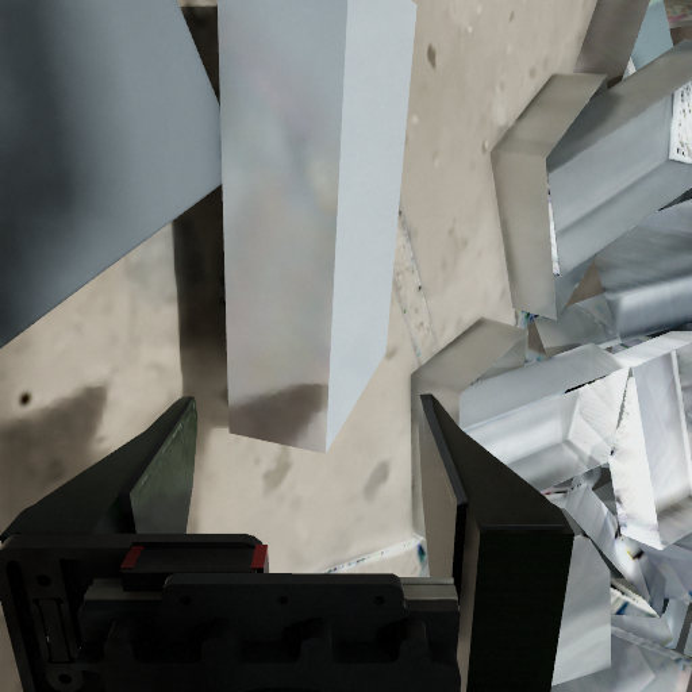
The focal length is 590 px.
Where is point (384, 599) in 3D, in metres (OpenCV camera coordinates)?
(0.008, 0.053, 0.123)

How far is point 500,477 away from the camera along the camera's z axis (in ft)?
0.522

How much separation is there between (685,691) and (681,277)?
0.583 m

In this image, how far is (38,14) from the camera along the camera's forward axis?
0.175m

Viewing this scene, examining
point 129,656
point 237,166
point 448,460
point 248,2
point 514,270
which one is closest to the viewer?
point 129,656

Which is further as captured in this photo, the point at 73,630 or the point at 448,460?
the point at 448,460

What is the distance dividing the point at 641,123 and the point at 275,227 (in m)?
0.501

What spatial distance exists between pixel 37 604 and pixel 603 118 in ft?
1.806

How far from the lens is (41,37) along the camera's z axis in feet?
0.583

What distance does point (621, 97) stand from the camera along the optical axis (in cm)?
52.8

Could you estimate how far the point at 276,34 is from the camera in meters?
0.216

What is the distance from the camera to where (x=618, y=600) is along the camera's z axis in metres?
0.727

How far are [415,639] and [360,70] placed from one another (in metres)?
0.202

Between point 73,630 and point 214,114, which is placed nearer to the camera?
point 73,630

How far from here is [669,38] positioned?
0.643m

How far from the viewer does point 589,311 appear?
0.633m

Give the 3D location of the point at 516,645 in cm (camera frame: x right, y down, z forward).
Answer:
(4.3, 7.5, 14.8)

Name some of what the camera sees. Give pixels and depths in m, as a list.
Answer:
- metal box (311, 218): 0.238 m
